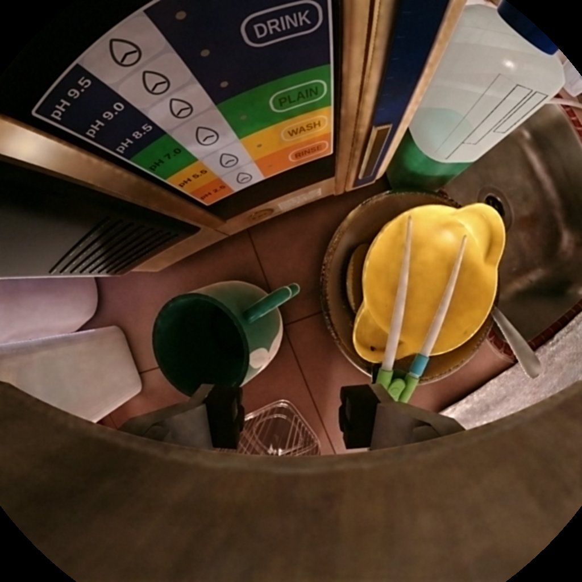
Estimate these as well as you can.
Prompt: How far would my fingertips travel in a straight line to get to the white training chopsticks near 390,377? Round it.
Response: around 10cm

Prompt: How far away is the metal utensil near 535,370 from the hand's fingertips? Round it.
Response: around 23cm

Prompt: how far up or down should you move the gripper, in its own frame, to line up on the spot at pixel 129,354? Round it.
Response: down by 4cm

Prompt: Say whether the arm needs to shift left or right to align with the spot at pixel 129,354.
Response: left

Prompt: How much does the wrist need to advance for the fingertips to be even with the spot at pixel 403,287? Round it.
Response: around 8cm

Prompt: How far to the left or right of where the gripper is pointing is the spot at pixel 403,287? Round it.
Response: right by 8cm

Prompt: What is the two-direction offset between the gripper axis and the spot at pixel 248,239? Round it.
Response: left by 4cm; up by 8cm

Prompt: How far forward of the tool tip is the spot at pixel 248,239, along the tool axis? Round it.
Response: around 14cm

